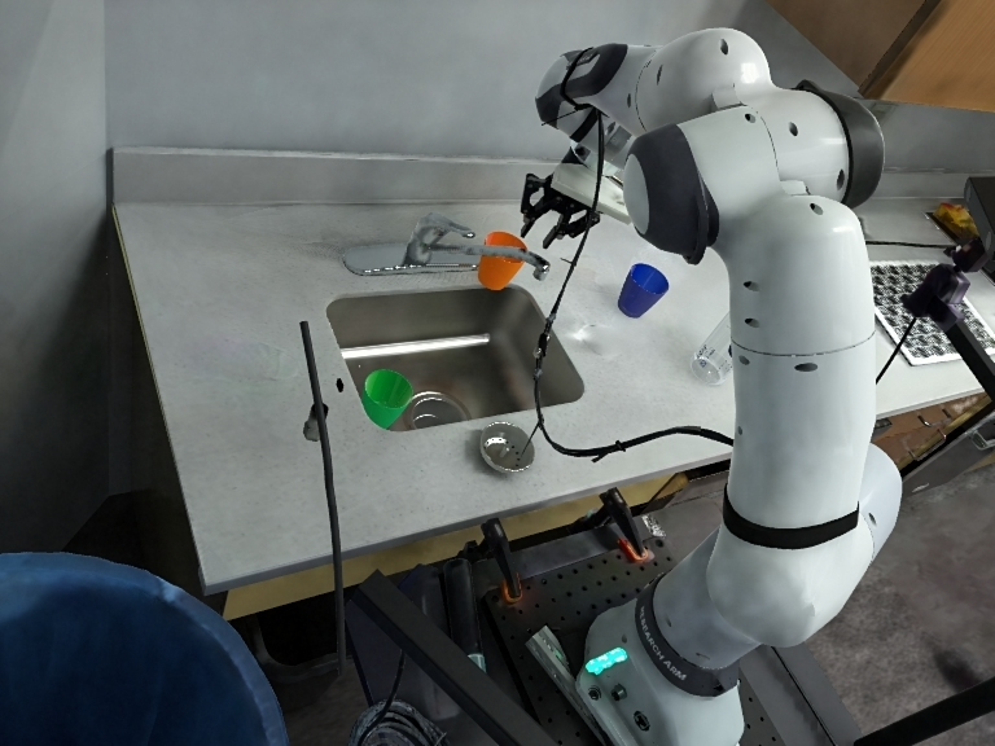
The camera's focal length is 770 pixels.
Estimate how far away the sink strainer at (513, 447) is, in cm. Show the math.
Real span ≈ 7.6 cm
Edges: (480, 447), (533, 447)
Span in pixels = 533 - 480 = 53 px
Distance = focal length · real span / span in pixels = 770 · 7.6 / 53 = 110.4 cm
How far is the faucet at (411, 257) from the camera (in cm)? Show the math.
Real span ≈ 6.1 cm
Edges: (410, 235), (412, 273)
Span in pixels = √((412 - 410)² + (273 - 235)²) = 38 px
Distance = focal length · real span / span in pixels = 770 · 6.1 / 38 = 123.6 cm
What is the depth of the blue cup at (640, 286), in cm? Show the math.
Real span ≈ 9.9 cm
Edges: (619, 309), (657, 270)
Span in pixels = √((657 - 619)² + (309 - 270)²) = 54 px
Distance = focal length · real span / span in pixels = 770 · 9.9 / 54 = 141.2 cm
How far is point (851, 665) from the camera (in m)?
2.206
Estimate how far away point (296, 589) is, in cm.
101.1
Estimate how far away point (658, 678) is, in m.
0.820
